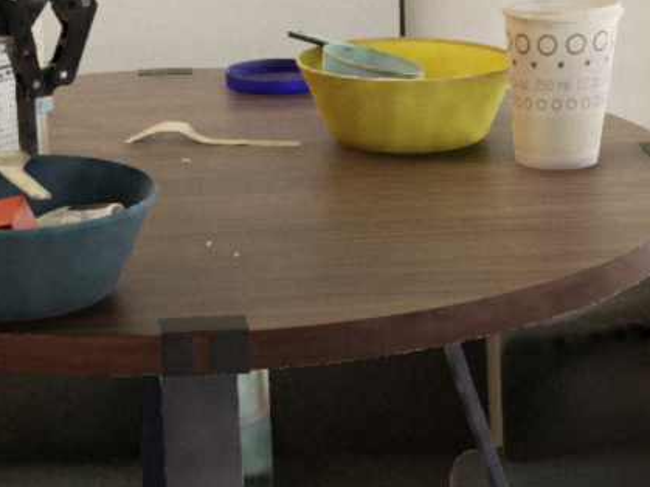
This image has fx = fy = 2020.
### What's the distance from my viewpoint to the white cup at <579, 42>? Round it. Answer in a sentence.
Along the camera's viewing axis, the white cup at <579, 42> is 1.5 metres out.

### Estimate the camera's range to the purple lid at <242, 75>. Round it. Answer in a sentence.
The purple lid at <242, 75> sits 1.8 metres from the camera.

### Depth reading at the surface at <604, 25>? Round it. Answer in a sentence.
The camera sees the surface at <604, 25> at a depth of 1.5 metres.

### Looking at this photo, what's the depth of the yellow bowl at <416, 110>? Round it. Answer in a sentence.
From the lens, the yellow bowl at <416, 110> is about 1.5 metres away.

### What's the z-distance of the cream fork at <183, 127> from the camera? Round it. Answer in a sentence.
From where the picture was taken, the cream fork at <183, 127> is about 1.6 metres away.

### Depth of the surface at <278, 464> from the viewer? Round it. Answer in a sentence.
The camera sees the surface at <278, 464> at a depth of 2.8 metres.

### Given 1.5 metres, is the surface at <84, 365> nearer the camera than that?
Yes

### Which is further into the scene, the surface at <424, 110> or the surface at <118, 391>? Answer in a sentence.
Of the surface at <424, 110> and the surface at <118, 391>, the camera is farther from the surface at <118, 391>.

